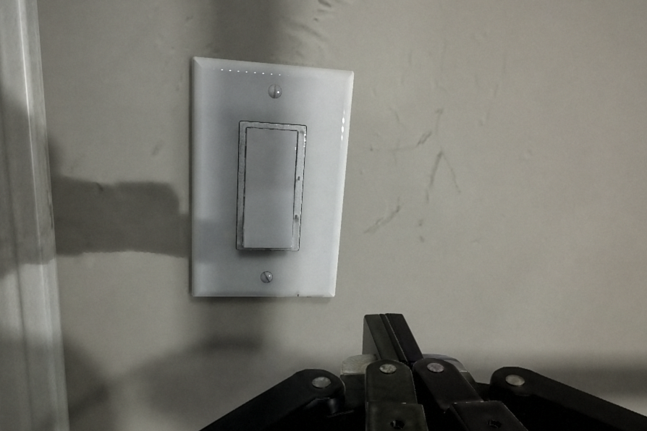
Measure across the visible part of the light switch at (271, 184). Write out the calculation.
Real size ≈ 12.1 cm
Endpoints: (271, 296), (273, 63)
Size in pixels = √((273 - 271)² + (296 - 63)²) = 233 px
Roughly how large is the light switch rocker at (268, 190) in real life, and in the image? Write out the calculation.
Real size ≈ 6.1 cm
Endpoints: (267, 247), (271, 128)
Size in pixels = √((271 - 267)² + (247 - 128)²) = 119 px
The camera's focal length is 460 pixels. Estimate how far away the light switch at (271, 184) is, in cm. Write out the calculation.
Distance from the camera = focal length × real size / size in pixels = 460 × 12.1 / 233 = 23.9 cm
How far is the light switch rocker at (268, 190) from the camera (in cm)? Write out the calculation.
Distance from the camera = focal length × real size / size in pixels = 460 × 6.1 / 119 = 23.6 cm
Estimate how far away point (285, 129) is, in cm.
23.2
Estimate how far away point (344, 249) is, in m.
0.263
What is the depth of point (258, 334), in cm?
26.9
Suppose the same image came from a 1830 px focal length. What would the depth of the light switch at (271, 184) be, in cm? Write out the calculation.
Distance from the camera = focal length × real size / size in pixels = 1830 × 12.1 / 233 = 95.0 cm
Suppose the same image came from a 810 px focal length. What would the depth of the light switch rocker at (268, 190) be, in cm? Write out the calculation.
Distance from the camera = focal length × real size / size in pixels = 810 × 6.1 / 119 = 41.5 cm
